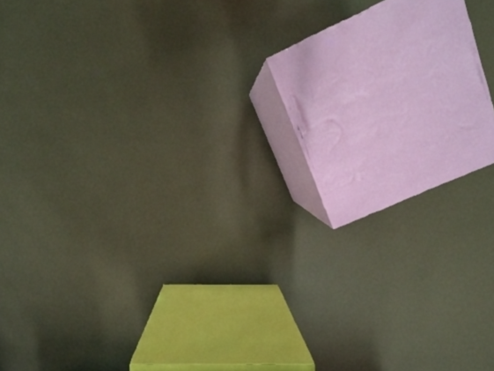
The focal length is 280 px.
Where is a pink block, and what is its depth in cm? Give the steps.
Pixel: (333, 113)
Edge pixels: (346, 19), (419, 193)
Span in the image = √((419 − 346)² + (193 − 19)²) = 189 px
True span ≈ 6.0 cm
Depth = focal length × true span / span in the image = 280 × 6.0 / 189 = 8.9 cm
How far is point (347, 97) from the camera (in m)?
0.09
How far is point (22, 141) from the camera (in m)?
0.15
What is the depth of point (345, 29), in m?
0.09
